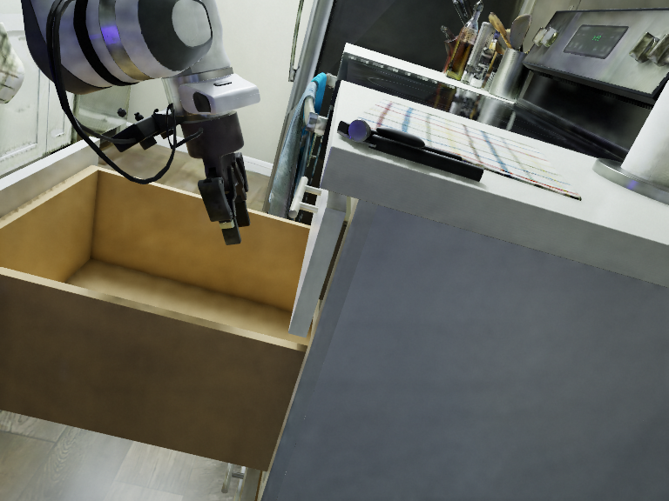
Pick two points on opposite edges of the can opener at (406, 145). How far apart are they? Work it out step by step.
Real size ≈ 13.8 cm
Endpoints: (338, 125), (484, 169)
Size in the image = √((484 − 338)² + (169 − 125)²) = 152 px
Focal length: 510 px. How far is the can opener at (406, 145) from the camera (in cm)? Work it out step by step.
Distance = focal length × real size ÷ size in the image = 510 × 13.8 ÷ 152 = 46.3 cm
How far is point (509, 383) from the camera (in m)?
0.559
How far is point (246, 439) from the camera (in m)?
0.658
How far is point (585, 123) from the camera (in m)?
1.166
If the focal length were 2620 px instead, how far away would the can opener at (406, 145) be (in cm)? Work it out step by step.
Distance = focal length × real size ÷ size in the image = 2620 × 13.8 ÷ 152 = 237.9 cm
